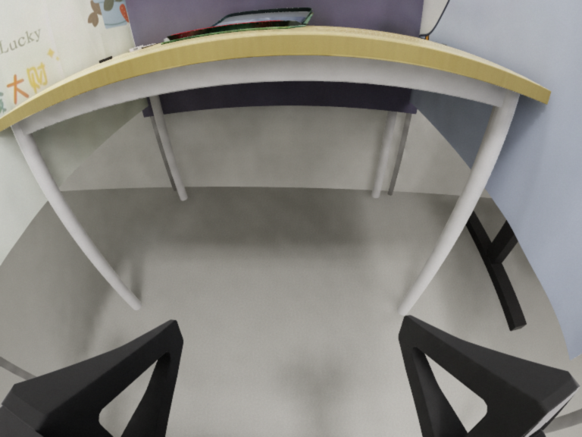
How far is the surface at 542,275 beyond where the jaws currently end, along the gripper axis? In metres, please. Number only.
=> 0.129
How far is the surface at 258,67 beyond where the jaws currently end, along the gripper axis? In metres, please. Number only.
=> 0.253
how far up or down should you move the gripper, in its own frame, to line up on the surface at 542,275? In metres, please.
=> down 0.092
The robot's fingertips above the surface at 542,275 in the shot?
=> no
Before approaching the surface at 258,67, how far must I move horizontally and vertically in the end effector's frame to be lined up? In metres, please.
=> left 0.036, up 0.164
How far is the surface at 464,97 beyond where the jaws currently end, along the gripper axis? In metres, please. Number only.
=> 0.251
